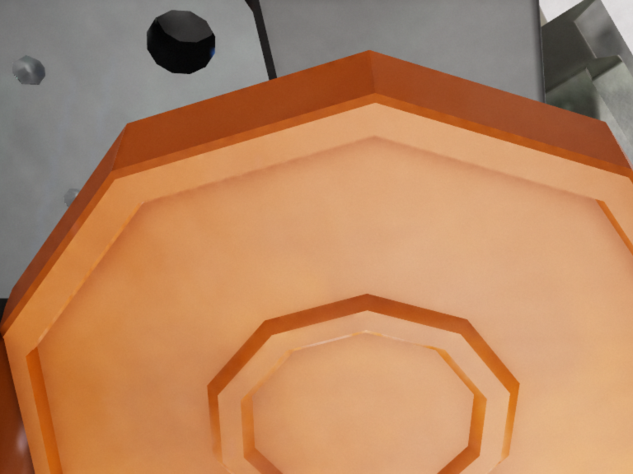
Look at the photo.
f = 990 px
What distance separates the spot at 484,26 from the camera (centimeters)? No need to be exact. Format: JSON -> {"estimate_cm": 17}
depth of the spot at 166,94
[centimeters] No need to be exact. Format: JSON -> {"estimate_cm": 16}
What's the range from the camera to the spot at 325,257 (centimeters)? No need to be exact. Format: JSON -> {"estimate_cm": 8}
